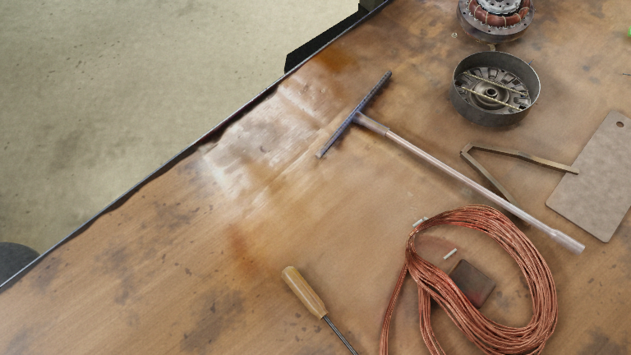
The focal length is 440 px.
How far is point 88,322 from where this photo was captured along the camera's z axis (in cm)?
62.8

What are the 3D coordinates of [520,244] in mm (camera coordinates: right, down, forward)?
(293, 96, 631)

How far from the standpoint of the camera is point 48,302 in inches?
25.33

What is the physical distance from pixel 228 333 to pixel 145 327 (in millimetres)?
119

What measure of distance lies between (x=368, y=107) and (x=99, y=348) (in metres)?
0.558

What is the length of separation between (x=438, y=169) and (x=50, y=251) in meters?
0.621

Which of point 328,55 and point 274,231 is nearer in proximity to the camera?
point 274,231

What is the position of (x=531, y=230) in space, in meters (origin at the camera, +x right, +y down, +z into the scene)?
(0.325, 0.080, 0.663)

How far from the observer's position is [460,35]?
33.57 inches

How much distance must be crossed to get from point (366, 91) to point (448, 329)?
421 mm

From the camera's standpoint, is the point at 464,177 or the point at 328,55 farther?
the point at 328,55

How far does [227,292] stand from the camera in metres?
0.638

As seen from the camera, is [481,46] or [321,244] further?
[481,46]

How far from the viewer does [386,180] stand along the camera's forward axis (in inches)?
28.01

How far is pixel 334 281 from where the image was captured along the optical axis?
63.9 cm

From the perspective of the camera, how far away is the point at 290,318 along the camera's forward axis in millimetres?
618

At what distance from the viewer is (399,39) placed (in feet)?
2.805
